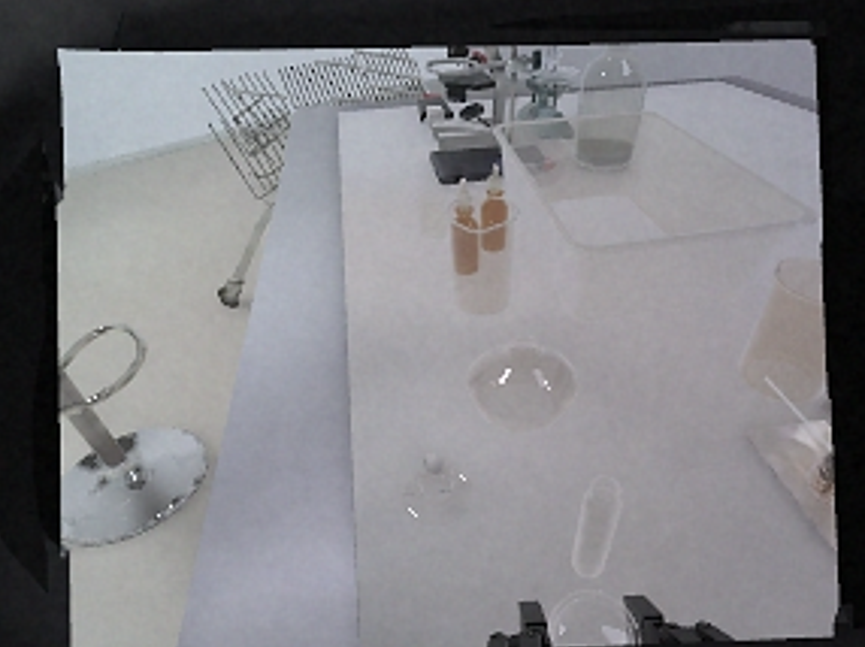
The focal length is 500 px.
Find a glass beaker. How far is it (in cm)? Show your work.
Pixel: (488, 267)
Endpoints: (482, 194), (482, 316)
Apparent size = 316 - 194 = 122 px
Actual size: about 12.5 cm
Distance from the camera = focal length * actual size / apparent size = 500 * 12.5 / 122 = 51.2 cm
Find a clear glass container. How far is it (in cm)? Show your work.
Pixel: (539, 394)
Endpoints: (486, 350), (556, 420)
Apparent size = sqrt((556 - 486)^2 + (420 - 350)^2) = 99 px
Actual size: about 7.8 cm
Distance from the camera = focal length * actual size / apparent size = 500 * 7.8 / 99 = 39.4 cm
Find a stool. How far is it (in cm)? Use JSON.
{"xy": [149, 494], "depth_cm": 124.2}
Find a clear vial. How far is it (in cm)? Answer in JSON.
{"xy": [594, 551], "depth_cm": 27.9}
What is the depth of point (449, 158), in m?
0.850
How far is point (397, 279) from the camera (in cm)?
57.9
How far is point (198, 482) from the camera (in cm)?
129.3
